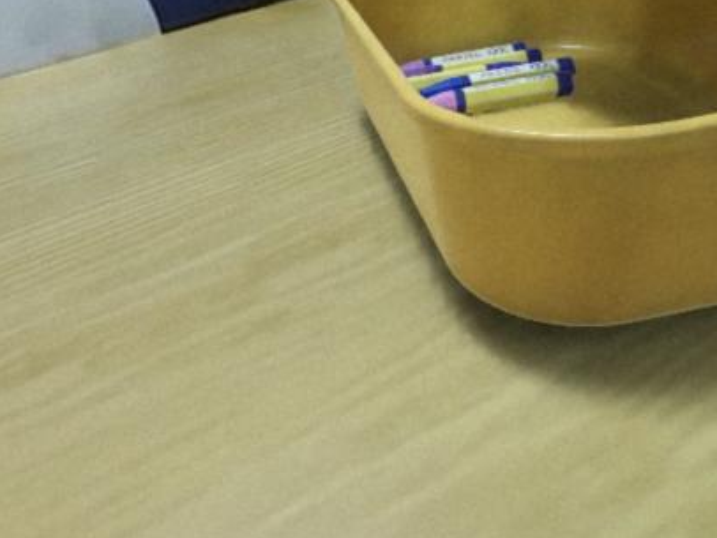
Taking depth into account, pixel (445, 16) and pixel (679, 37) are 11 cm apart.
Pixel (679, 37) sits 29 cm from the camera.
Pixel (465, 270) and pixel (657, 210) are 6 cm apart.
Between pixel (657, 210) and pixel (451, 217), the lens is nearest to pixel (657, 210).
Looking through the camera, pixel (465, 270) is about 19 cm away.
